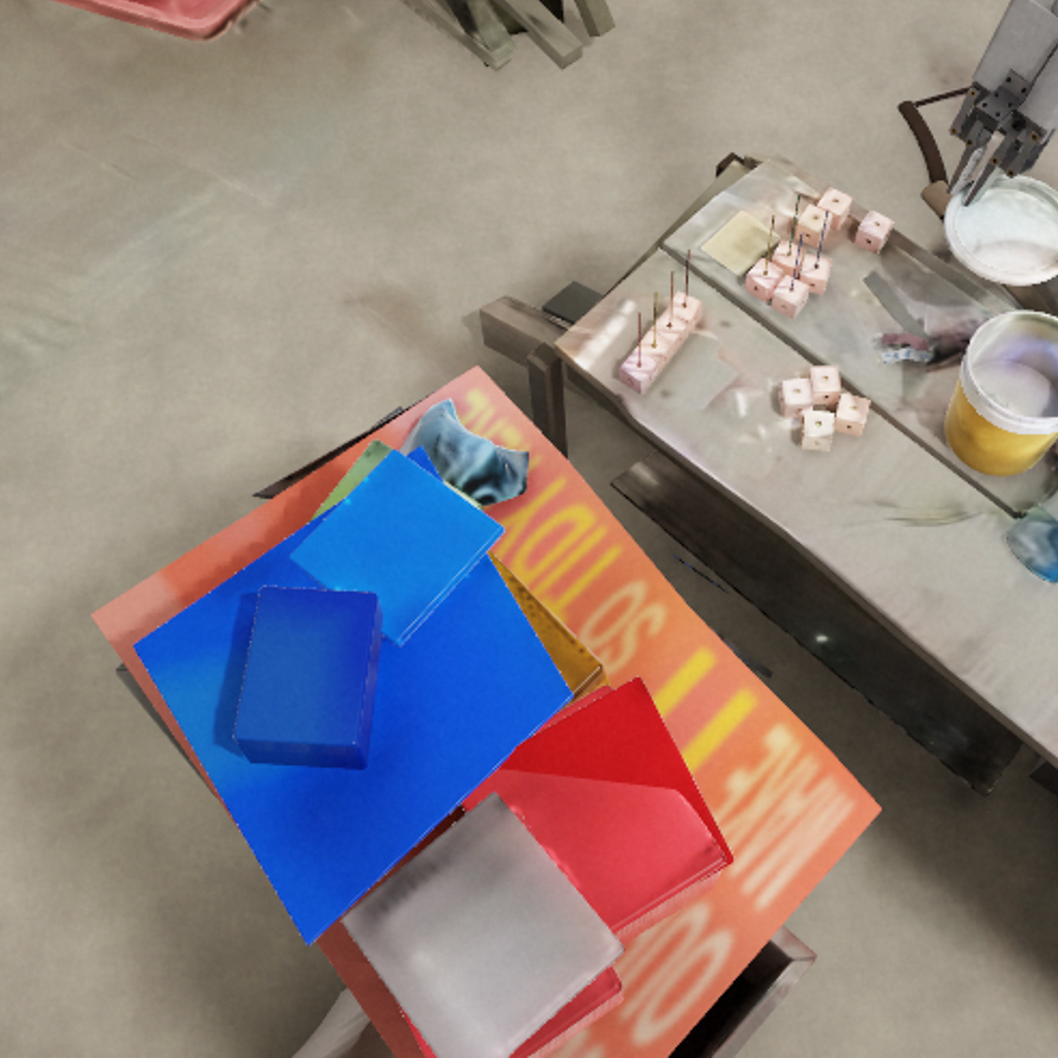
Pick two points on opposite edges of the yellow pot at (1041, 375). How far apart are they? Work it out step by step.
Real size ≈ 16.9 cm
Edges: (980, 472), (1057, 318)
Size in the image = sqrt((1057 - 980)^2 + (472 - 318)^2) = 172 px
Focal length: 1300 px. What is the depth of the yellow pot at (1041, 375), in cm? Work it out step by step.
Depth = focal length * real size / size in the image = 1300 * 16.9 / 172 = 127.7 cm
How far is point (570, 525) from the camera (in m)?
1.188
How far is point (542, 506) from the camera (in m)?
1.199
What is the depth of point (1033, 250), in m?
1.295
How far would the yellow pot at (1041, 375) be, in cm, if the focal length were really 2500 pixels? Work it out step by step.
Depth = focal length * real size / size in the image = 2500 * 16.9 / 172 = 245.6 cm
